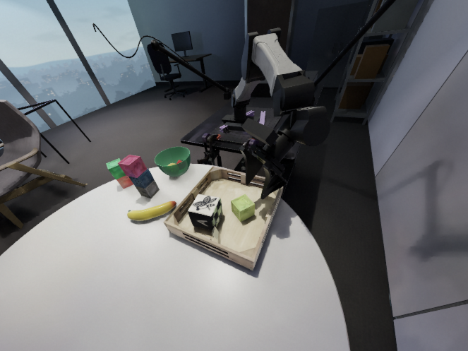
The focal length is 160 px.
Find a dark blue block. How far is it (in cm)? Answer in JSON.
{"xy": [145, 180], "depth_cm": 59.1}
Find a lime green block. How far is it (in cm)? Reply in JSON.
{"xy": [240, 203], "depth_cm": 49.5}
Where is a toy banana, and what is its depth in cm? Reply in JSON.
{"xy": [147, 211], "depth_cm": 54.0}
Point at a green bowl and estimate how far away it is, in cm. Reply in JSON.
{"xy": [166, 155], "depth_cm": 73.9}
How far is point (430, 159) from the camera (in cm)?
93.2
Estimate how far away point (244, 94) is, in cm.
68.1
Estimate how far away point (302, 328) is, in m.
0.321
